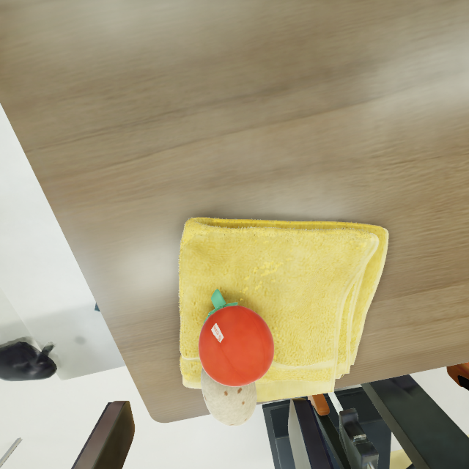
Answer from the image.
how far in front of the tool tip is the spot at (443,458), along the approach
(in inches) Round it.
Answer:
4 inches.
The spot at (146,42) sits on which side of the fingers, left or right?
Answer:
Left.
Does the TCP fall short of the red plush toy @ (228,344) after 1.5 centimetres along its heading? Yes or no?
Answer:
Yes.
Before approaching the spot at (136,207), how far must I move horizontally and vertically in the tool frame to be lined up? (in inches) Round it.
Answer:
3 inches left, then 3 inches up.
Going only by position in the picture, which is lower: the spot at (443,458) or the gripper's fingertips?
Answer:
The spot at (443,458).
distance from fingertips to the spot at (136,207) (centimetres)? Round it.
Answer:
14 centimetres.
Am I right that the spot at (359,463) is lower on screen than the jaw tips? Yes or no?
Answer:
Yes.
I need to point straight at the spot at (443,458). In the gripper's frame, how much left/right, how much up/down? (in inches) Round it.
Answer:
11 inches right, then 10 inches down.
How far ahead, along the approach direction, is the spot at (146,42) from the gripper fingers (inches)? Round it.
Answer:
4 inches.
